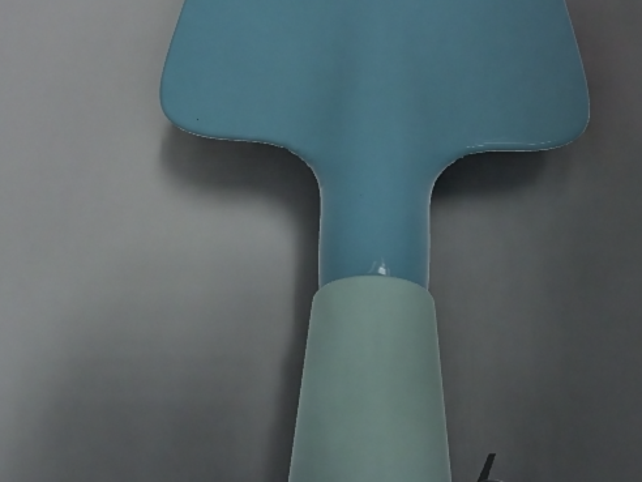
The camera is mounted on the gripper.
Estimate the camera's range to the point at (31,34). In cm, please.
About 16.7cm
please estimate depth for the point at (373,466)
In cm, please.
About 9.2cm
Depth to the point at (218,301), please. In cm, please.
About 14.0cm
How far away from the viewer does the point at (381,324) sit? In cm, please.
About 10.1cm
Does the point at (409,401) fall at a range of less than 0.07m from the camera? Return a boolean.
False
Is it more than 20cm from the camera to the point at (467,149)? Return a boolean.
False
